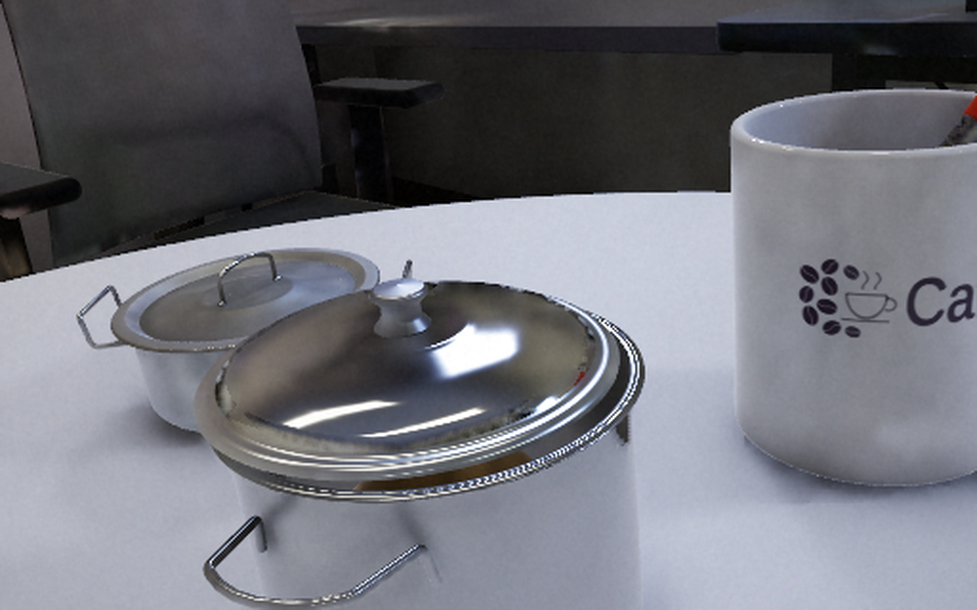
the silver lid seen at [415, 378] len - 3.6 inches
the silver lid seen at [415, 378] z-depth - 7.3 inches
